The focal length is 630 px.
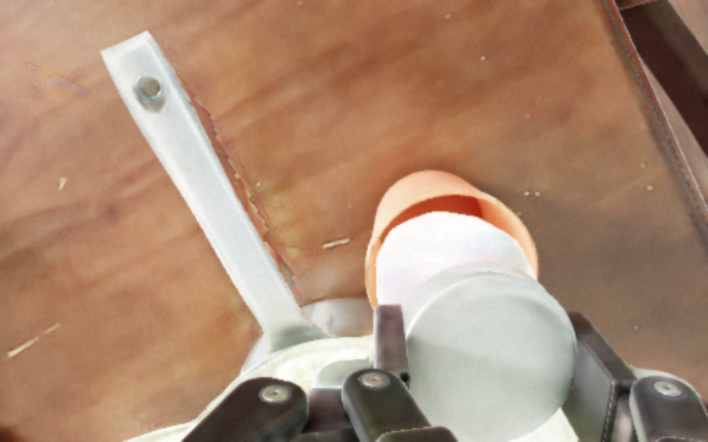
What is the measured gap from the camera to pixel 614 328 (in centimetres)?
38.0

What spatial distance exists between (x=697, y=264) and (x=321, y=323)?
0.221 m

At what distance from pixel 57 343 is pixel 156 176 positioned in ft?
0.407

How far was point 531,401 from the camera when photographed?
0.484 ft

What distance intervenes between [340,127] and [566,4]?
0.133 m

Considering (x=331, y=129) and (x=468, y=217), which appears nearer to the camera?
(x=468, y=217)

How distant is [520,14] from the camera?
1.081 feet

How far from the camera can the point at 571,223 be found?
0.361m

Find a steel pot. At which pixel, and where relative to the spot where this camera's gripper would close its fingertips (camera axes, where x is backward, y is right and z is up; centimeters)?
(165,112), offset (-8.5, -10.6, 7.4)

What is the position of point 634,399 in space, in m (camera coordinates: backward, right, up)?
(-0.117, 0.052, -0.033)

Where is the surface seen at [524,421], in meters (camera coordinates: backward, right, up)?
(-0.148, 0.040, -0.047)

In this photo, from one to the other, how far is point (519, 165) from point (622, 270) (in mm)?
90

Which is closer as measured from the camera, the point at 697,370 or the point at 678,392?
the point at 678,392

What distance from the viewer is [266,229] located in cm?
36.3

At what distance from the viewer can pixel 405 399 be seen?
0.112 meters

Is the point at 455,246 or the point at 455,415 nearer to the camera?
the point at 455,415

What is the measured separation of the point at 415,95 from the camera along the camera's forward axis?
34.1 cm

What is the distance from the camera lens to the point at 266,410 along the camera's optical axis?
0.108 m
